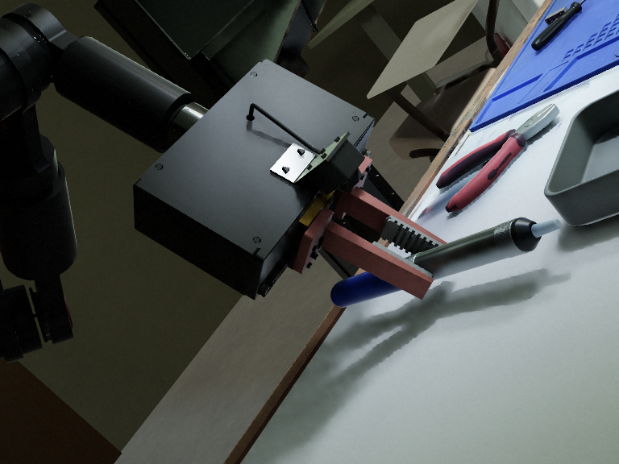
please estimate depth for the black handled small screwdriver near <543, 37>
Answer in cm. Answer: 65.5 cm
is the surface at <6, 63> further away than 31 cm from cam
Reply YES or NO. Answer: YES
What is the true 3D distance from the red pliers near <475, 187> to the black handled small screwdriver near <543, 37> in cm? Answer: 23.2 cm
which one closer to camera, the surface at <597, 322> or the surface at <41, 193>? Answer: The surface at <597, 322>
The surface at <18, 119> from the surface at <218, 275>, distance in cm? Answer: 17.9 cm
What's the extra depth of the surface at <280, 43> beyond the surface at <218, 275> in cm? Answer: 47.7 cm
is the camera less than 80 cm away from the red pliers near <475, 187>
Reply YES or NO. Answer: YES
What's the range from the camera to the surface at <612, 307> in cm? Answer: 31.4 cm
